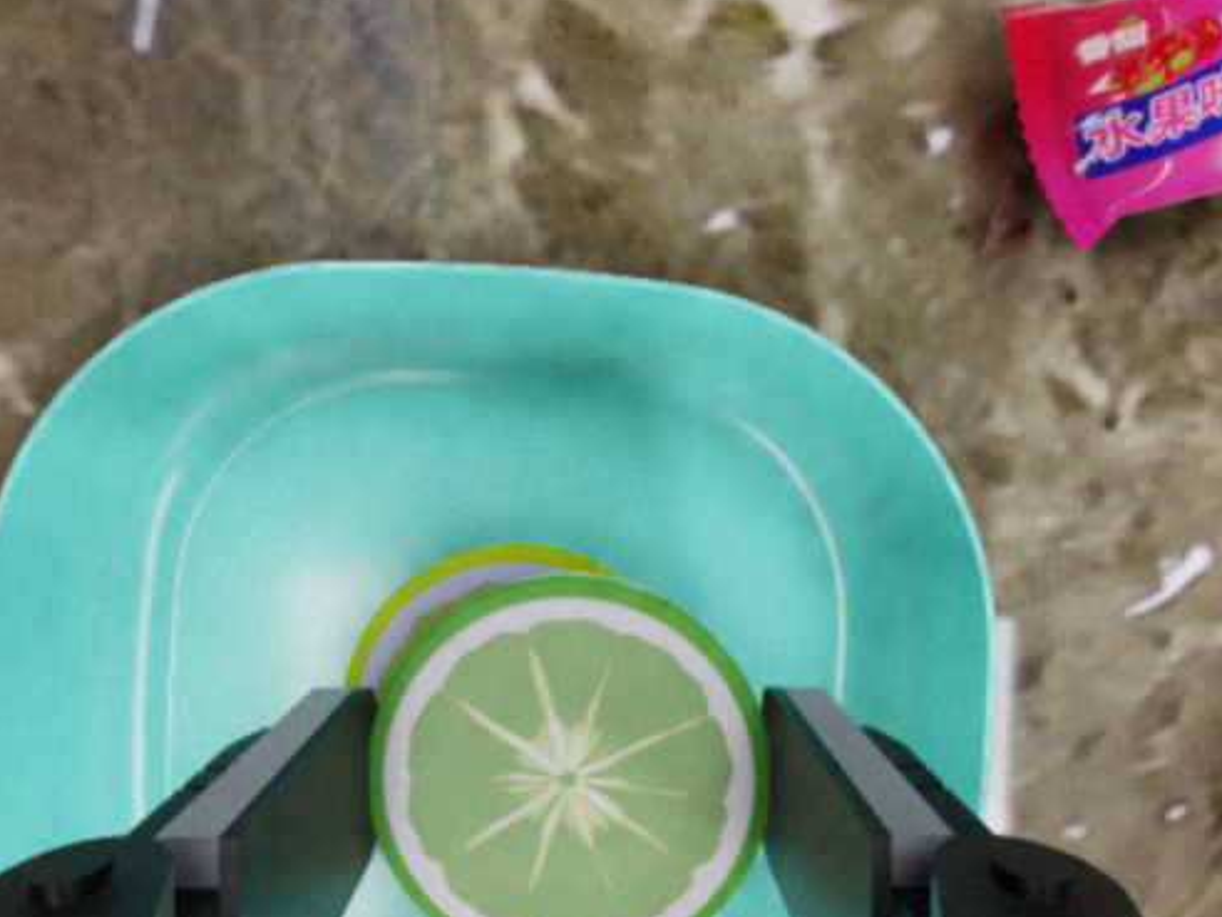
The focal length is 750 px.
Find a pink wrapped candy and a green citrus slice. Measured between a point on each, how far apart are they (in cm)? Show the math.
Pink wrapped candy: at (1205, 105), depth ≈ 10.3 cm
Green citrus slice: at (607, 756), depth ≈ 9.2 cm
Difference across the image ≈ 11.9 cm
Depth difference = 10.3 - 9.2 = 1.1 cm
Total distance = √(difference across the image² + depth difference²) = √(11.9² + 1.1²) = 12.0 cm
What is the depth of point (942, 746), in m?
0.105
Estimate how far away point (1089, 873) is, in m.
0.052
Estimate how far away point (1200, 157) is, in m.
0.105
